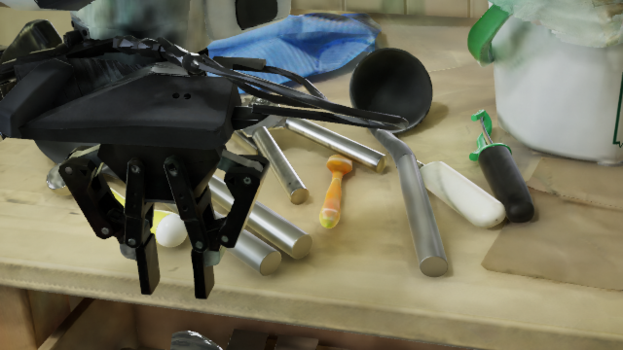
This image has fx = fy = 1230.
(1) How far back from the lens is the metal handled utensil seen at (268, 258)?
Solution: approx. 93.2 cm
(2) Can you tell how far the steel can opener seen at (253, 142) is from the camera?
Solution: approx. 112.8 cm
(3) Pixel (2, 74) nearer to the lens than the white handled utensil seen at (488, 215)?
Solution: yes
